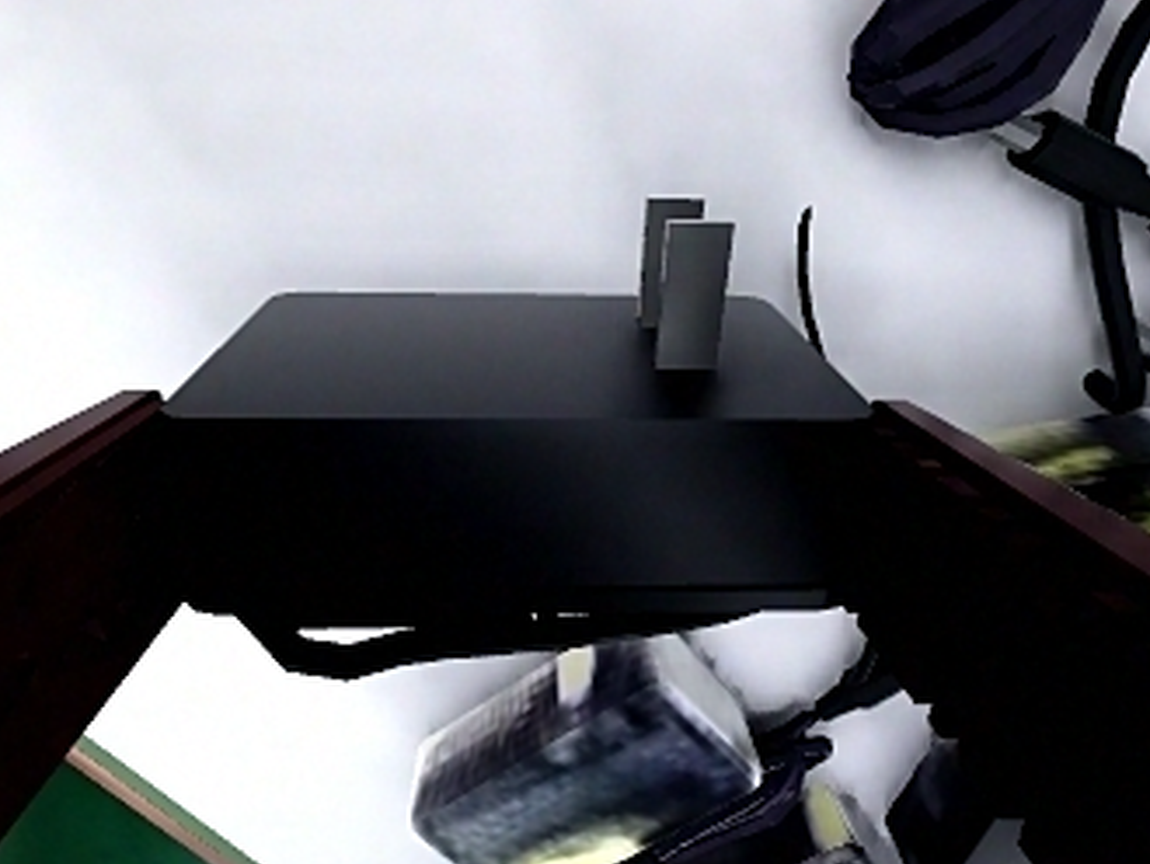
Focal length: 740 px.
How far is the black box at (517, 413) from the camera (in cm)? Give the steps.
Actual size ≈ 6.4 cm
Edges: (164, 431), (863, 397)
Size in the image = √((863 - 164)² + (431 - 397)²) = 700 px
Distance = focal length × actual size / size in the image = 740 × 6.4 / 700 = 6.8 cm
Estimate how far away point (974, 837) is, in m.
0.17
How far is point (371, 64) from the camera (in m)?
0.12
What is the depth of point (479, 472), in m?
0.07
